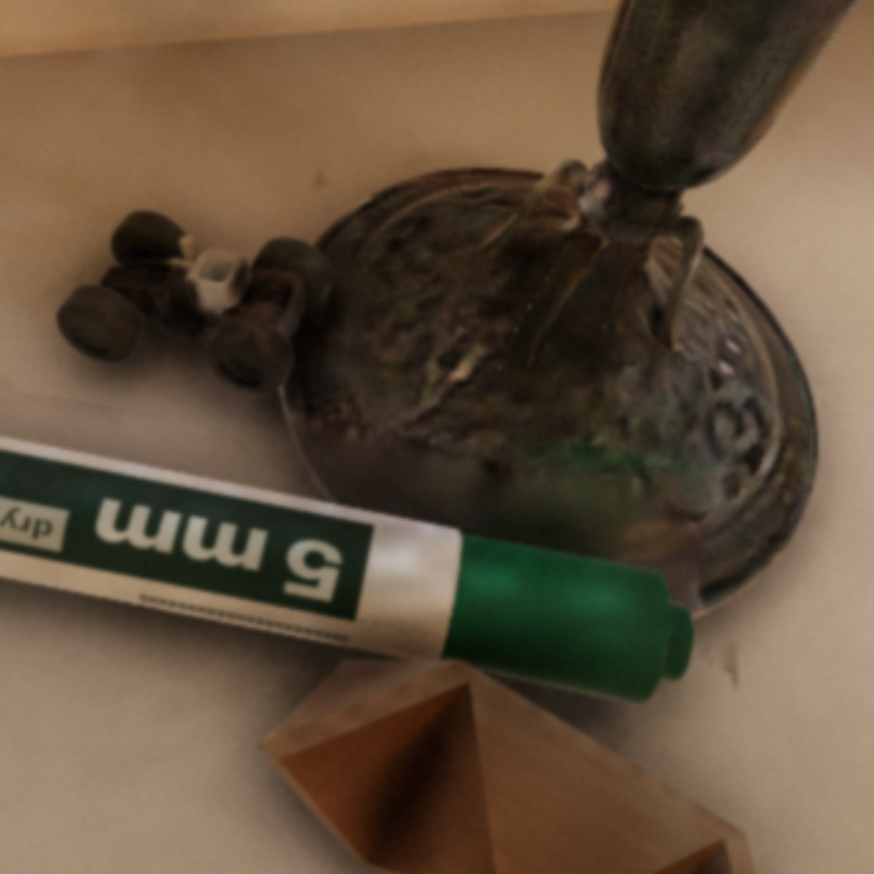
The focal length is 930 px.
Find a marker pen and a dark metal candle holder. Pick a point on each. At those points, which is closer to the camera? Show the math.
Marker pen: at (369, 560), depth: about 11.7 cm
Dark metal candle holder: at (572, 384), depth: about 13.7 cm
Compare the depths: 11.7 < 13.7
Closer: marker pen
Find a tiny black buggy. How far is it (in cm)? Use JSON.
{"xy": [268, 306], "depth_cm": 14.2}
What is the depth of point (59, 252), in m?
0.16
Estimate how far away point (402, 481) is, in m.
0.14
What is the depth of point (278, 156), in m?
0.19
